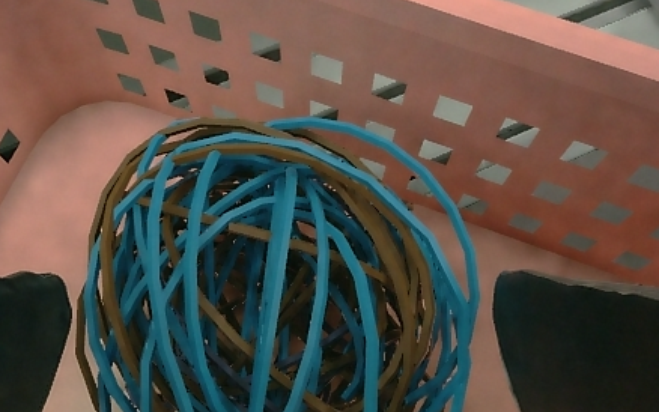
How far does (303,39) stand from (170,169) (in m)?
0.046

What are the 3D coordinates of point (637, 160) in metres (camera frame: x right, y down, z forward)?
(0.068, -0.010, 0.152)

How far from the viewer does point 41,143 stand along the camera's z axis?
203 millimetres

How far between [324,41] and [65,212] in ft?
0.321

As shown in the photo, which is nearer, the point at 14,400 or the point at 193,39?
the point at 14,400

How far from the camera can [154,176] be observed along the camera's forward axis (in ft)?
0.446

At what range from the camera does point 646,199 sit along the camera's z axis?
0.164m

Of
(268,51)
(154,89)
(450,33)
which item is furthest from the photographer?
(268,51)

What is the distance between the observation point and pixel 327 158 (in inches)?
5.22

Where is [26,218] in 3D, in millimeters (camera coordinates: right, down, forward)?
(-91, 4, 194)

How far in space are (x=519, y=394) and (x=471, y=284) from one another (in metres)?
0.030

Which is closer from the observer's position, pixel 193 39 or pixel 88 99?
pixel 193 39

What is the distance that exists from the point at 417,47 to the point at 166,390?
0.090 m

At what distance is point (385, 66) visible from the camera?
0.153m

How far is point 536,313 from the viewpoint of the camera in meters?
0.106

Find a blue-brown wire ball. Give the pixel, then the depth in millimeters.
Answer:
(166, 355), 115 millimeters

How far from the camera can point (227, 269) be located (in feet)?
0.517

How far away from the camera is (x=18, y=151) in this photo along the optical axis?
0.196 m
